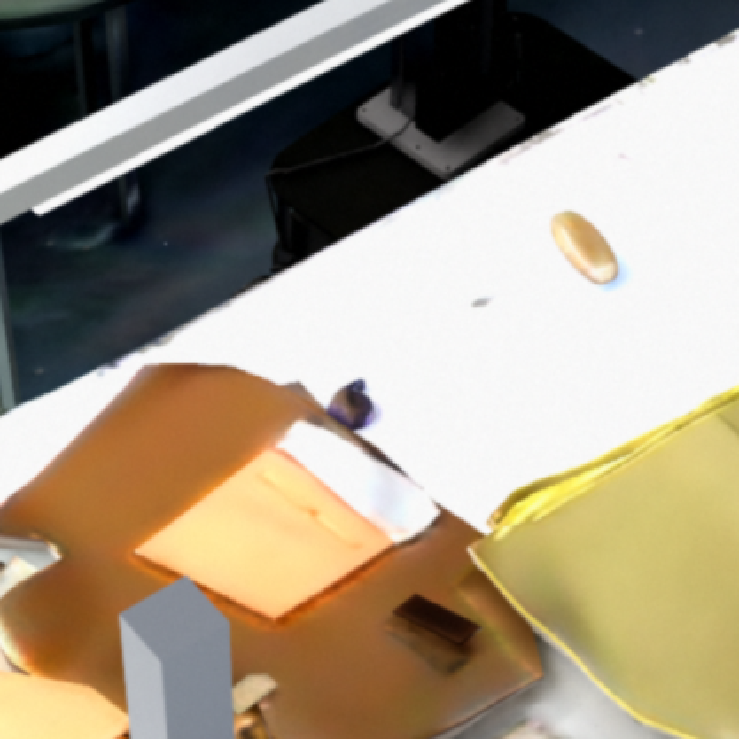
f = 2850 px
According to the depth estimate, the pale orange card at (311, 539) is 304 centimeters from the camera.
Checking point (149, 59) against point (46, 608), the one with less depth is point (46, 608).
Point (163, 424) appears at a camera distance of 317 centimeters.
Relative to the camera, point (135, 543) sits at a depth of 305 centimeters.
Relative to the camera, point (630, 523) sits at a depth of 305 centimeters.
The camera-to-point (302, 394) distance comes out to 322 centimeters.
